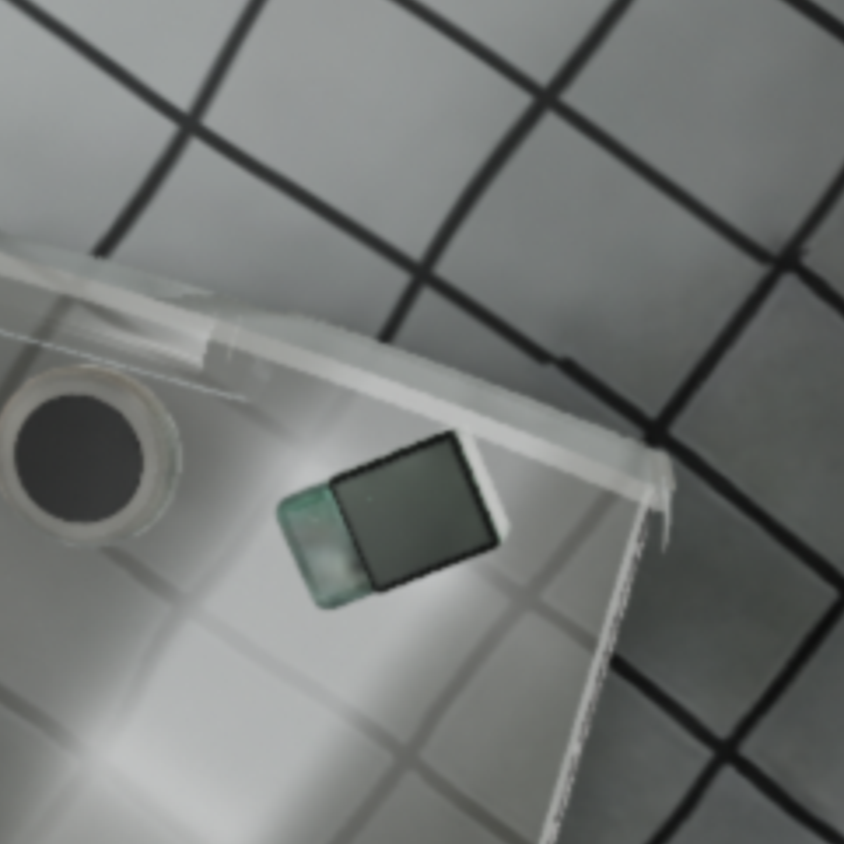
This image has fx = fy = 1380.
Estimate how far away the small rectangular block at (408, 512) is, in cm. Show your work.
Actual size ≈ 3.3 cm
Edges: (294, 558), (489, 480)
Size in the image = sqrt((489 - 294)^2 + (558 - 480)^2) = 210 px
Distance = focal length * actual size / size in the image = 1380 * 3.3 / 210 = 21.7 cm
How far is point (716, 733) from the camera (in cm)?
25.4
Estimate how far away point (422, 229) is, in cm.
24.0
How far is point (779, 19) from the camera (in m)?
0.232
